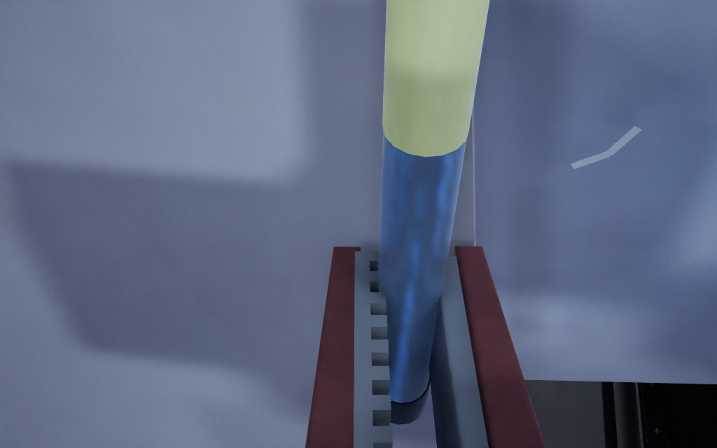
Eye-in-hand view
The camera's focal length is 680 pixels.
Question: The spot at x=92, y=326 is how far from the camera?
Options: 37.8 centimeters | 83.0 centimeters | 182.5 centimeters | 17.2 centimeters
Answer: 17.2 centimeters

Question: From where this photo was taken, how far away is the spot at x=106, y=162?
Options: 6.7 centimeters | 12.6 centimeters | 3.6 centimeters
Answer: 12.6 centimeters

Question: Tell me which of the spot at x=357, y=52 and the spot at x=117, y=355 sits nearer to the lens.
Options: the spot at x=117, y=355 | the spot at x=357, y=52
Answer: the spot at x=357, y=52

Question: distance from camera to the spot at x=246, y=248?
Options: 25.4 centimeters | 47.2 centimeters | 13.7 centimeters
Answer: 13.7 centimeters

Question: So how far away from us is the spot at x=35, y=318 in this picture?
Options: 10.5 centimeters | 17.4 centimeters | 29.0 centimeters
Answer: 17.4 centimeters

Question: Estimate how far from the lens the spot at x=120, y=334 is.
Options: 61.3 centimeters | 32.5 centimeters | 115.6 centimeters | 17.2 centimeters
Answer: 17.2 centimeters

